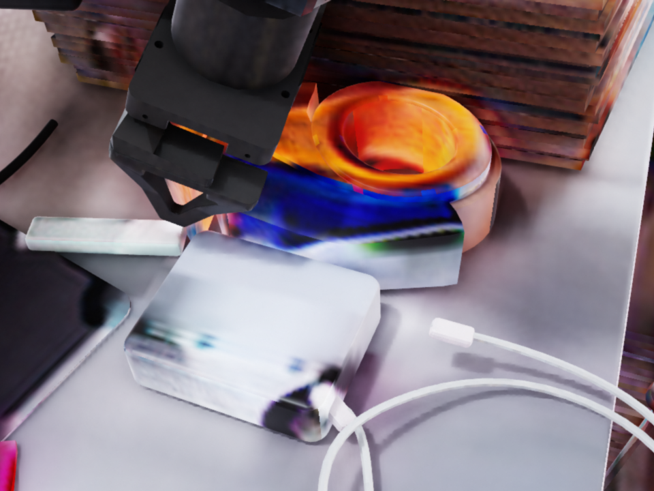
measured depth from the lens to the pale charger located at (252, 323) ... 425 mm.
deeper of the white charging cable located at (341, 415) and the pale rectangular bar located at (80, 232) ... The pale rectangular bar.
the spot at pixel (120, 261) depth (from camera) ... 492 mm.
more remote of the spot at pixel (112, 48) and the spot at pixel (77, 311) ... The spot at pixel (112, 48).
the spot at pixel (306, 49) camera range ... 421 mm.
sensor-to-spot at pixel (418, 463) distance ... 406 mm.
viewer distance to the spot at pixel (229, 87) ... 399 mm.
